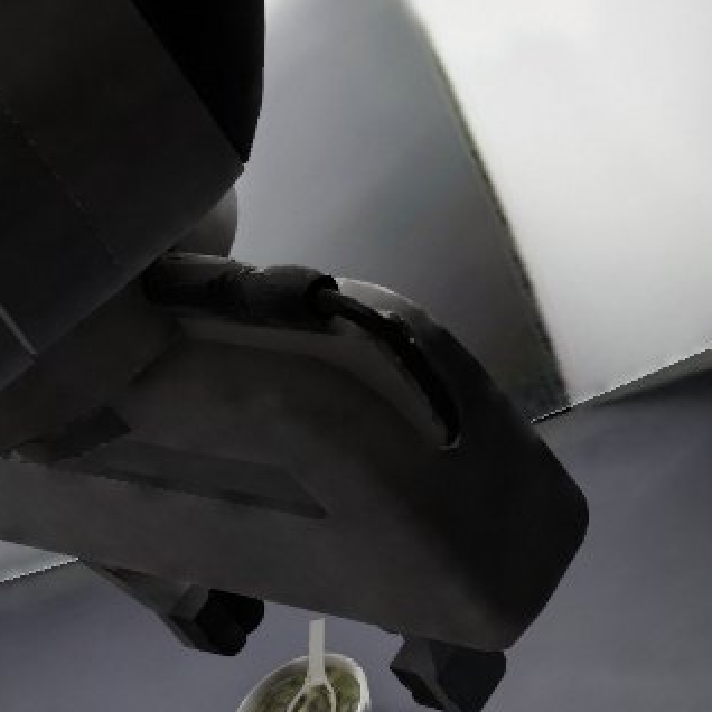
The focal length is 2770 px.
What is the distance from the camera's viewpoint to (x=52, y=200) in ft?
1.385

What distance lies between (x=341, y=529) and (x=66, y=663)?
1.063 feet

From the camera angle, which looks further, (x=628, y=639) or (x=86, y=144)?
(x=628, y=639)

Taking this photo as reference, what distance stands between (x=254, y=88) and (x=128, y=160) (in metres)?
0.031

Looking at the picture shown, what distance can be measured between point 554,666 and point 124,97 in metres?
0.358

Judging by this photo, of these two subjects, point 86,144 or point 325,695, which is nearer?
point 86,144

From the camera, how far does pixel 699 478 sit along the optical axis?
2.522 feet

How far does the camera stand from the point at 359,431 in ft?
1.695

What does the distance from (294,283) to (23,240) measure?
9.7 centimetres

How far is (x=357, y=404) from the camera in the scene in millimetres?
518

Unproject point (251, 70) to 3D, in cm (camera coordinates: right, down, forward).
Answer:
(-1.7, -4.6, 44.5)

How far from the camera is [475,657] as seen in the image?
0.610 m

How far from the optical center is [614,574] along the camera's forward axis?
2.488 ft

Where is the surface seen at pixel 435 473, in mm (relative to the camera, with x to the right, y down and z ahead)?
(15, 22, 524)

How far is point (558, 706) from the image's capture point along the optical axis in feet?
2.406

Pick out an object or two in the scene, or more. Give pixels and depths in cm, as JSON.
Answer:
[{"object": "small white bowl", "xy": [319, 695], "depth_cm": 75.5}]

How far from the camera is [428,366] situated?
51.1 cm
